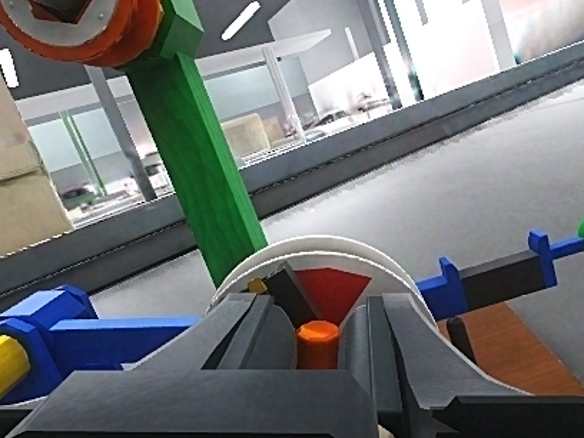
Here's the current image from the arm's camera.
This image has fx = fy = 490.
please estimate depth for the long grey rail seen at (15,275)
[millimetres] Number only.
636

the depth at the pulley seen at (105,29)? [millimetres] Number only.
121

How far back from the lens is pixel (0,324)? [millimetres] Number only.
156

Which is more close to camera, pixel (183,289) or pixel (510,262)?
pixel (510,262)

